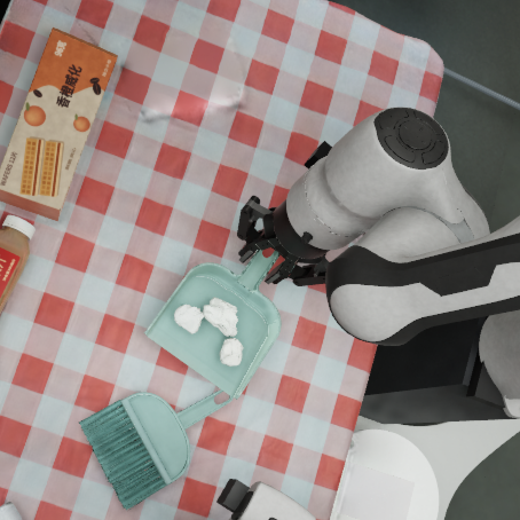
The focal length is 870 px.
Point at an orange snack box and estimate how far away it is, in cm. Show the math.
Location: (78, 87)
Opposite edges: (23, 209), (84, 41)
Span in pixels = √((84 - 23)² + (209 - 41)²) = 179 px
Physical span ≈ 22.6 cm
Distance from the camera = focal length · physical span / span in pixels = 870 · 22.6 / 179 = 109.8 cm
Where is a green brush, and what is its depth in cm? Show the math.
Location: (109, 439)
Opposite edges: (144, 391), (186, 468)
Span in pixels = √((186 - 144)² + (468 - 391)²) = 88 px
Physical span ≈ 10.9 cm
Distance from the camera = focal length · physical span / span in pixels = 870 · 10.9 / 88 = 107.8 cm
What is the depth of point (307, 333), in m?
1.14
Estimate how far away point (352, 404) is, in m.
1.14
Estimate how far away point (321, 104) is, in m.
1.20
